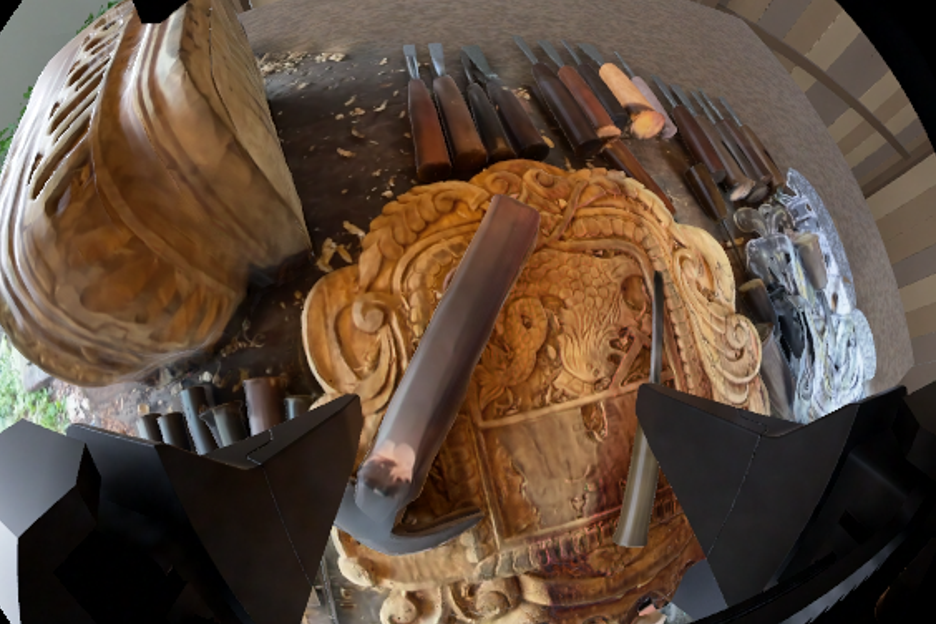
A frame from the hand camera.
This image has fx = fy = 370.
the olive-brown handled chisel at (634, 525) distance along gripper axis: 6 cm
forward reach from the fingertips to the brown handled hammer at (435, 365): 11 cm
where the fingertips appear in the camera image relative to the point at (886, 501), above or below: above
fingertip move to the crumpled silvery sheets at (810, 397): right by 40 cm, down by 11 cm, forward by 16 cm
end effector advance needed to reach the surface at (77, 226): 3 cm
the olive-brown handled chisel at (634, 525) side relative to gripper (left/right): right
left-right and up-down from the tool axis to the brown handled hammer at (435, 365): left by 3 cm, down by 3 cm
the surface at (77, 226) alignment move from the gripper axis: left by 21 cm, up by 7 cm
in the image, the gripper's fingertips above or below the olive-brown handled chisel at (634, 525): above
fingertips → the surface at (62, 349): 29 cm
